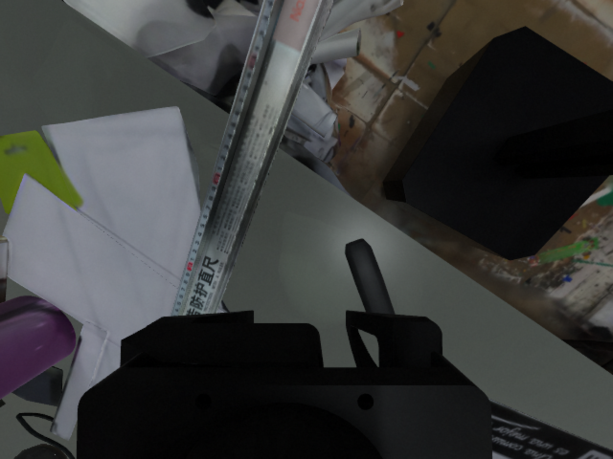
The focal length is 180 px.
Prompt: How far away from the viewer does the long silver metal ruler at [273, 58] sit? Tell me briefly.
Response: It's about 14.4 cm away.

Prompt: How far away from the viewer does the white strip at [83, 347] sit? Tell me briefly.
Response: It's about 23.0 cm away.

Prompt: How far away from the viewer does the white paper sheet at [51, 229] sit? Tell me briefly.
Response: It's about 19.6 cm away.

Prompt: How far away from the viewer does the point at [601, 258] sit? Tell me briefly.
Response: It's about 91.6 cm away.

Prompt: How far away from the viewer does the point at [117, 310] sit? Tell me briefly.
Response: It's about 21.5 cm away.

